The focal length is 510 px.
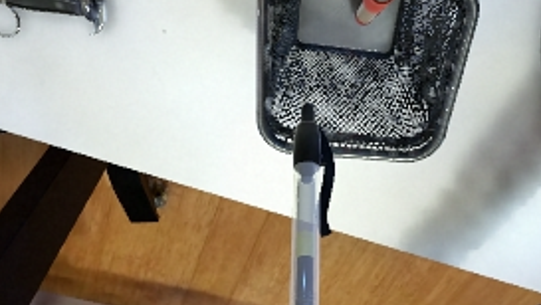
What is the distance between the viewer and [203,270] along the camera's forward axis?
5.196 ft

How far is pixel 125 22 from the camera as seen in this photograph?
14.79 inches

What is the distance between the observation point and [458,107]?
0.387 meters

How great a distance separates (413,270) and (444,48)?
1370 millimetres

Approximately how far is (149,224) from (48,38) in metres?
1.155

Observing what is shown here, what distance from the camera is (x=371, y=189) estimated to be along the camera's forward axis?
438mm

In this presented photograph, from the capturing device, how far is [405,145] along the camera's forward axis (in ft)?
0.910

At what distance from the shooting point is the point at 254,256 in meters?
1.533

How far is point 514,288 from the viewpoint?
1.529 metres

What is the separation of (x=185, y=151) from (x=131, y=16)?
0.367 feet

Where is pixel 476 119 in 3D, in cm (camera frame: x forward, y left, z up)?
(39.1, -16.3, 2.6)

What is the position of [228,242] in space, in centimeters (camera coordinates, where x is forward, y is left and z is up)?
(150.8, 11.9, -26.7)

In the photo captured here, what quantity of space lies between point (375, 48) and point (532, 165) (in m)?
0.179

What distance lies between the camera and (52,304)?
1.654 m

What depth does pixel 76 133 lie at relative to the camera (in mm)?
432

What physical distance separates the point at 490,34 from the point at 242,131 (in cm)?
19.9

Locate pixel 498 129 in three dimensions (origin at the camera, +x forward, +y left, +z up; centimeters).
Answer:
(39.4, -18.2, 1.8)
